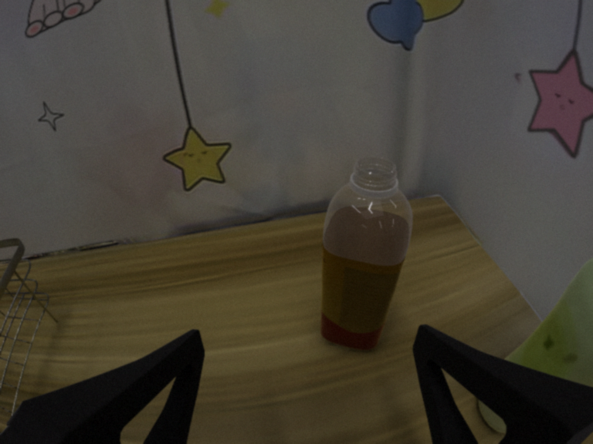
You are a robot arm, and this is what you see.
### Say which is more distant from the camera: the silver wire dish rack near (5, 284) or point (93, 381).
The silver wire dish rack near (5, 284).

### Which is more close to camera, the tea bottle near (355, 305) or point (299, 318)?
The tea bottle near (355, 305).

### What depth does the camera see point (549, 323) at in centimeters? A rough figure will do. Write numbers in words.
Twelve centimetres.

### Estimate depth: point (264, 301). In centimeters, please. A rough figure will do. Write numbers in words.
Twenty-nine centimetres.

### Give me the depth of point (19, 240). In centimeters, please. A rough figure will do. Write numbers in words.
Twenty-one centimetres.

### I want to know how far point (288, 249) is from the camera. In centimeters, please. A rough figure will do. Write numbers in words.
Thirty-six centimetres.

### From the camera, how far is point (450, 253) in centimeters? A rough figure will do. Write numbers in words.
Thirty-three centimetres.

